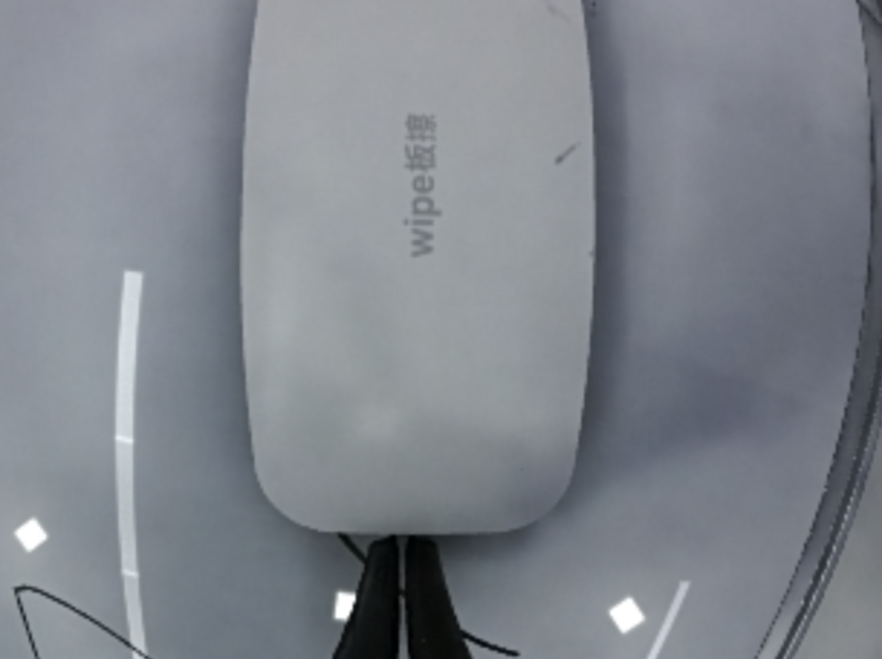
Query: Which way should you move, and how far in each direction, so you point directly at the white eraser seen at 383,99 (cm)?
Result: 0.3 centimetres left / 9.1 centimetres up
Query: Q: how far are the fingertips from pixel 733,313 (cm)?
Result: 9.9 centimetres
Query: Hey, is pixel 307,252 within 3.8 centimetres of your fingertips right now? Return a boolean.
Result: false
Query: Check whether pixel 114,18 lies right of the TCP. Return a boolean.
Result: false
